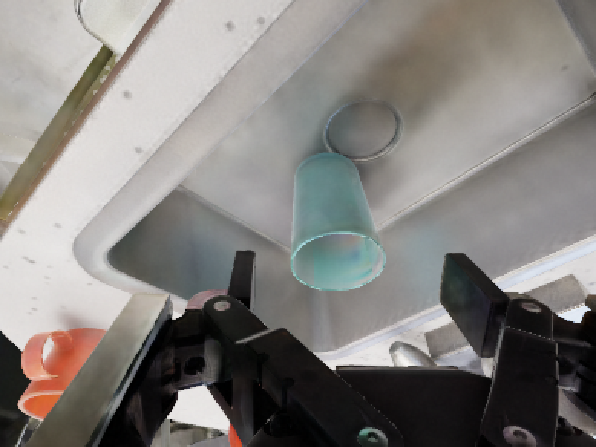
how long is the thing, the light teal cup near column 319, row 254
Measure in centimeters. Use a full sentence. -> Lengthwise, the light teal cup near column 319, row 254 comes in at around 7.6 cm.
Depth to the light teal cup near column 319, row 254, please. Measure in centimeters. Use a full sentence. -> The estimated depth of the light teal cup near column 319, row 254 from the camera is 23.5 cm.
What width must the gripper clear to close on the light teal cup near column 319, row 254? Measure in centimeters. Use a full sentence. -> The estimated width of the light teal cup near column 319, row 254 is 4.1 cm.
